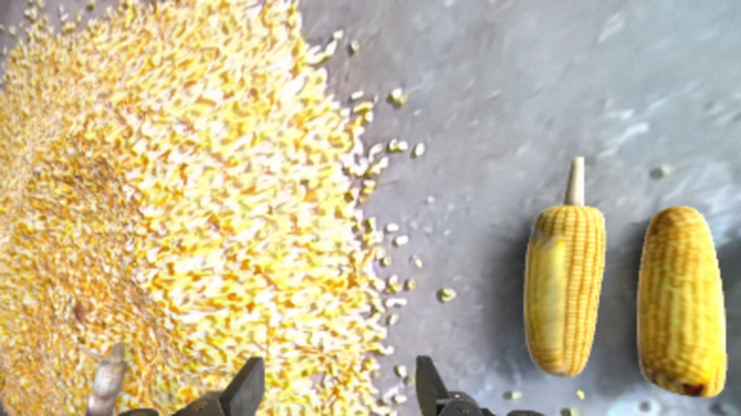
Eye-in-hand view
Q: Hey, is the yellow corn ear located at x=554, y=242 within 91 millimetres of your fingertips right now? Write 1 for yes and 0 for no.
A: 0
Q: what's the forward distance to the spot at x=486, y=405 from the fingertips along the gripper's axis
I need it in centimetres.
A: 17.3 centimetres
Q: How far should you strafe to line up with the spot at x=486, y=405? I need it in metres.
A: Right: 0.159 metres
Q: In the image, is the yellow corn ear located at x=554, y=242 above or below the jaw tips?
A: Above
